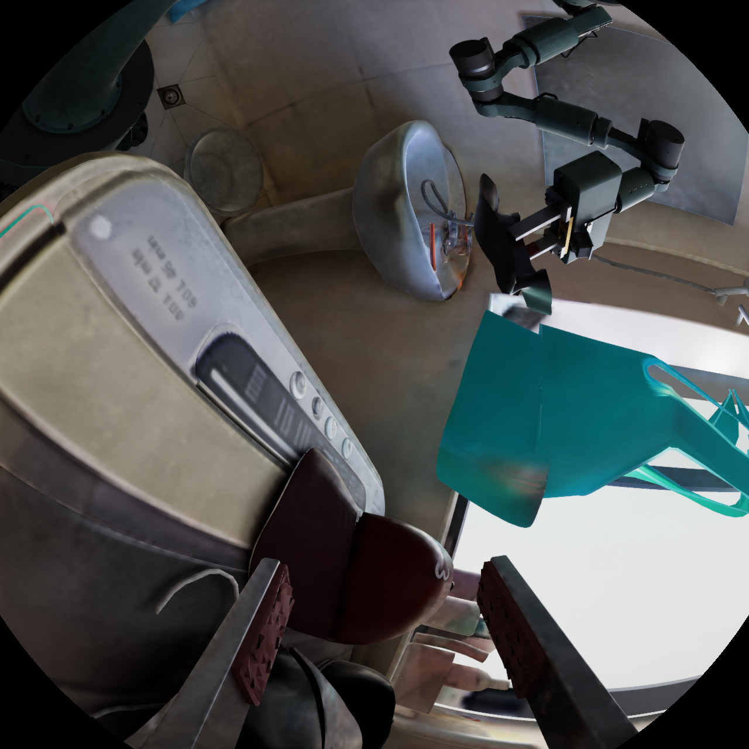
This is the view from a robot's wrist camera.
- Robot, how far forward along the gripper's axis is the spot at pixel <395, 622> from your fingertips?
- 102 mm.
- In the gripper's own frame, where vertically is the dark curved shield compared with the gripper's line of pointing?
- Up 187 mm.
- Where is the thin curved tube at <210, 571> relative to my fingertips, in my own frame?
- Left 84 mm, down 37 mm and forward 40 mm.
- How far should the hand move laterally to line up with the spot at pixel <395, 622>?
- Right 13 mm.
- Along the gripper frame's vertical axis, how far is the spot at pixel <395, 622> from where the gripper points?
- Down 130 mm.
